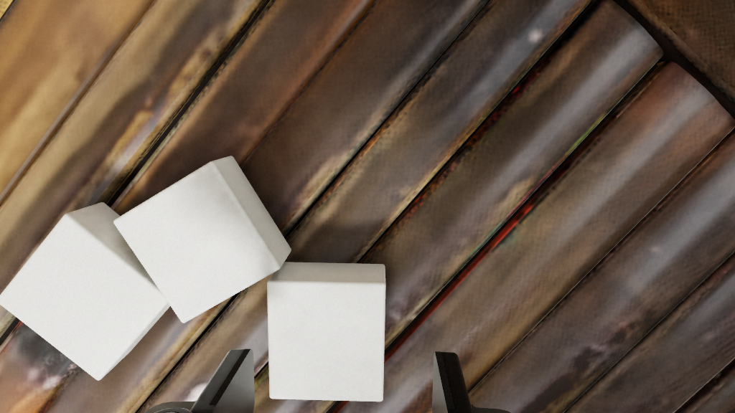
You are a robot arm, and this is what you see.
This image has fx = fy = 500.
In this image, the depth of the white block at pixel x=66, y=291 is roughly 18.9 cm.
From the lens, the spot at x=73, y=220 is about 18.4 cm away.
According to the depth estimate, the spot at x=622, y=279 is 21.0 cm from the camera.
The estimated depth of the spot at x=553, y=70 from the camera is 19.6 cm.
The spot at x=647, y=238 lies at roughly 20.7 cm from the camera.
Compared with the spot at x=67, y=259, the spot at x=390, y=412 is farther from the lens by 3.6 cm.
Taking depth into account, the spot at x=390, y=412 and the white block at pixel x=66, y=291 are 14.2 cm apart.
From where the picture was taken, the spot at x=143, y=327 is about 19.1 cm away.
